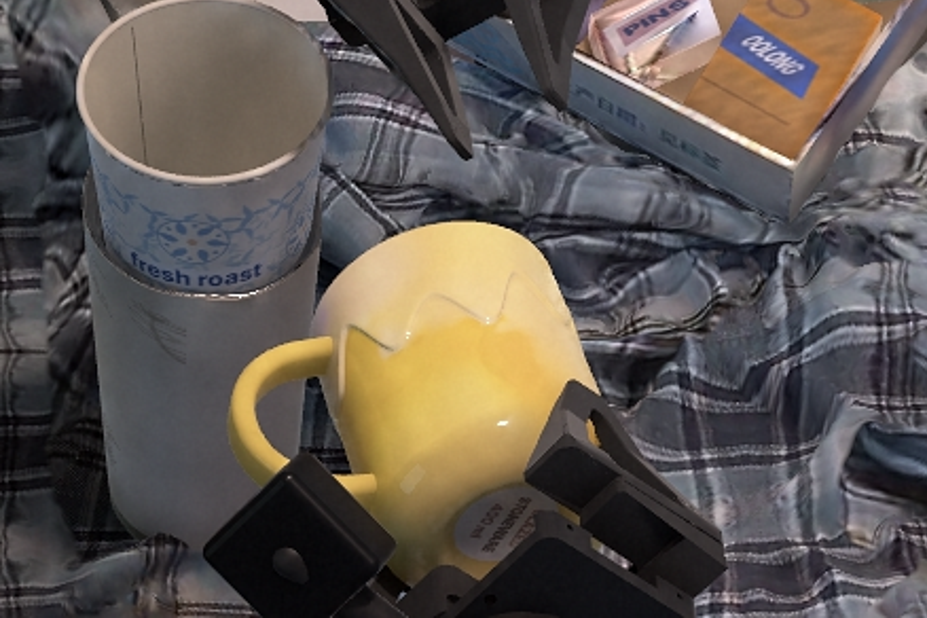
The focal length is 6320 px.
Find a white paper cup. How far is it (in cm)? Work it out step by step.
Location: (185, 81)
Edges: (88, 143), (323, 143)
Apparent size = 323 - 88 = 235 px
Actual size: about 8.0 cm
Distance from the camera = focal length * actual size / apparent size = 6320 * 8.0 / 235 = 215.1 cm
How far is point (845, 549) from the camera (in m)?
2.341
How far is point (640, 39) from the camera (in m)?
2.437
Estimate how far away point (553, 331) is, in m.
2.022
